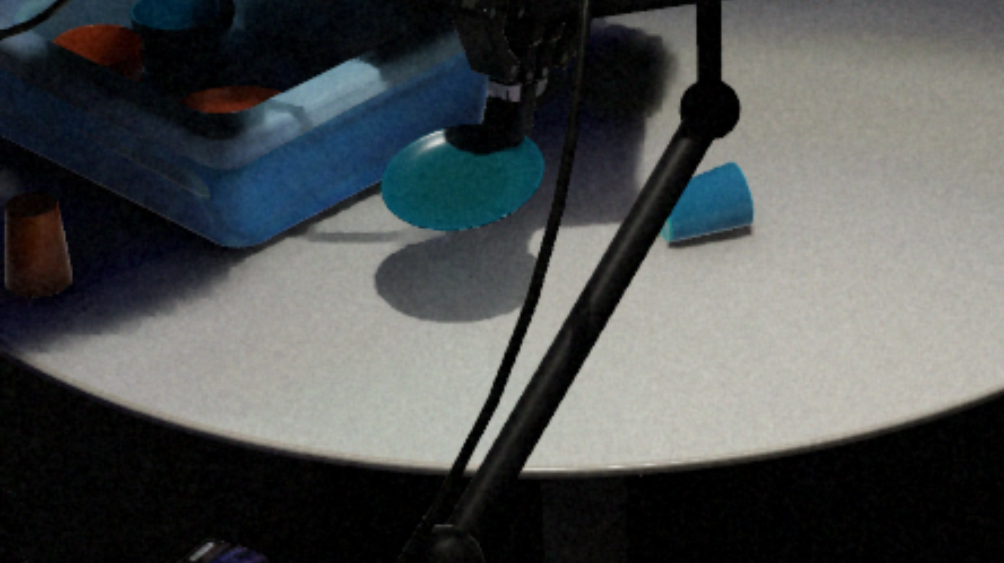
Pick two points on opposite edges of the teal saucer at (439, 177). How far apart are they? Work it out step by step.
Actual span ≈ 9.6 cm
Edges: (382, 177), (542, 177)
Span in pixels = 542 - 382 = 160 px
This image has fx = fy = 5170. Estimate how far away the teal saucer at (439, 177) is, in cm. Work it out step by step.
Depth = focal length · actual span / span in pixels = 5170 · 9.6 / 160 = 310.2 cm
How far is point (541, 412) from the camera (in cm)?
241.7
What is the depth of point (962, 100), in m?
3.270
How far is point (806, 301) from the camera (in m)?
3.064
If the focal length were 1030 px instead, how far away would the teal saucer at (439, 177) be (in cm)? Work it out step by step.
Depth = focal length · actual span / span in pixels = 1030 · 9.6 / 160 = 61.8 cm
